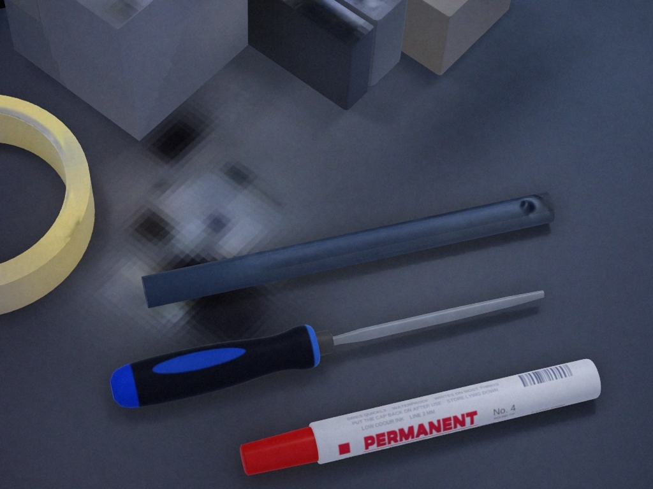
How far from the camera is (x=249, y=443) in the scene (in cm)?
59.8

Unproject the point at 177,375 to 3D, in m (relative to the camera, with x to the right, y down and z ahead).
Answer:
(-0.059, 0.052, 0.605)

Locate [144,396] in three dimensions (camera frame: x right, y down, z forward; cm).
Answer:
(-7.2, 6.1, 60.4)

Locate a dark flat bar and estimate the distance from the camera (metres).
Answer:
(406,239), 0.651 metres

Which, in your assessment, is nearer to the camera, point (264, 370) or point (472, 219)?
point (264, 370)

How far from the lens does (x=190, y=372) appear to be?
0.606 m

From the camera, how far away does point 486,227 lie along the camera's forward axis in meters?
0.658

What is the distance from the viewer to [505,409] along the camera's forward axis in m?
0.609

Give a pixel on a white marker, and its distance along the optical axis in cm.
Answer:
(356, 428), 59.9 cm

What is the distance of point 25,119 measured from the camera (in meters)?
0.664

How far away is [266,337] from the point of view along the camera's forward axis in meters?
0.620

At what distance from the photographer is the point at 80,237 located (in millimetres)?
643

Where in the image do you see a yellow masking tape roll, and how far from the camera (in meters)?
(23, 131), 0.670 meters

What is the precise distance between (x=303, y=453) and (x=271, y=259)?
90 millimetres

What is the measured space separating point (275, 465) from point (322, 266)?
0.309 ft

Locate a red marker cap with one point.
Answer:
(286, 444)

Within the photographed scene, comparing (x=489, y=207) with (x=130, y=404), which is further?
(x=489, y=207)

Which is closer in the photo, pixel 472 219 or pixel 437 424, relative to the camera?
pixel 437 424

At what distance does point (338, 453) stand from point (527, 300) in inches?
4.27

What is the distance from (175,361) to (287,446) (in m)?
0.057

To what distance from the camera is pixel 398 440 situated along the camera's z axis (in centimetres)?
60.3
